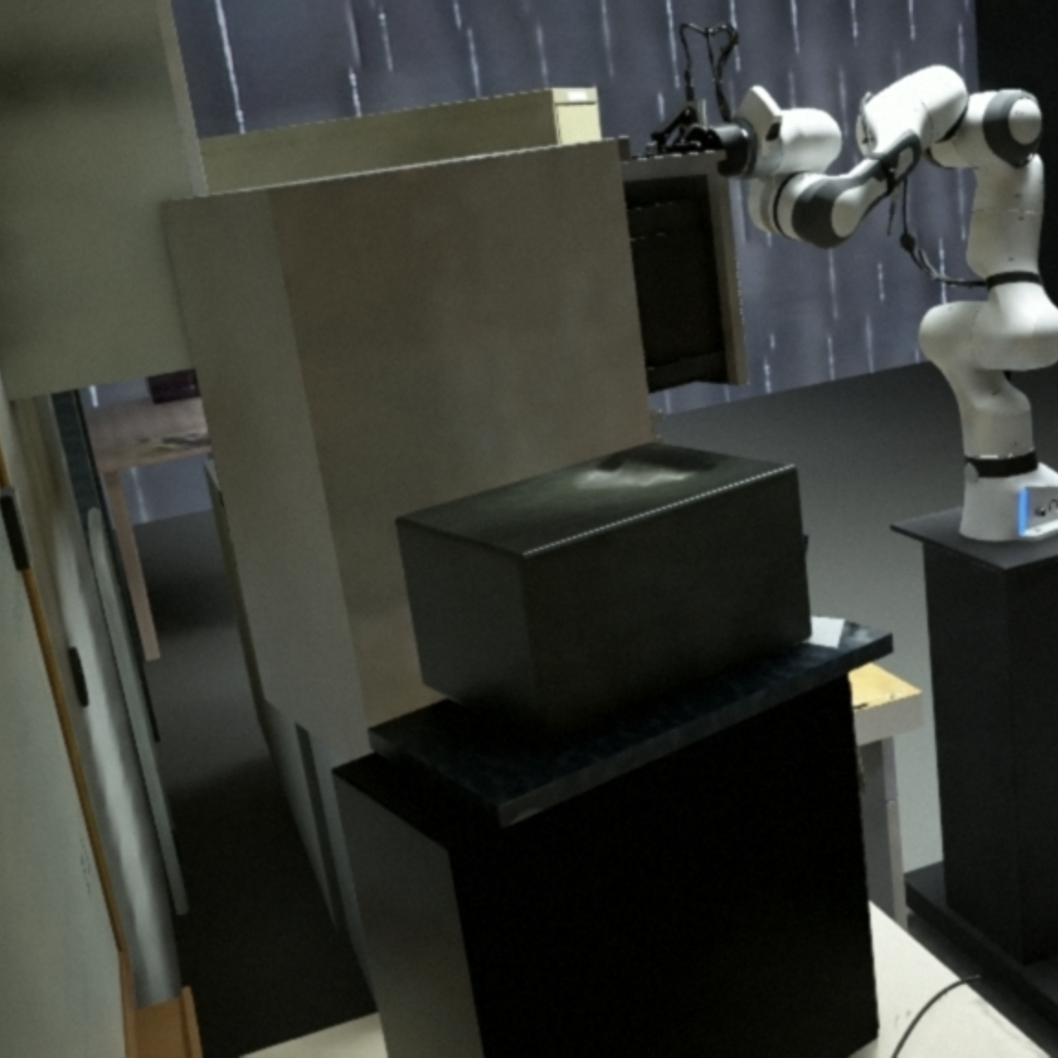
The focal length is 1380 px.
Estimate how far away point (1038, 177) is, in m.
2.208
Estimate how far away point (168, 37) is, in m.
1.712
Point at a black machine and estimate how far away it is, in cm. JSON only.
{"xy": [507, 893], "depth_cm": 104.3}
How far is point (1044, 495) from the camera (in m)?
2.292
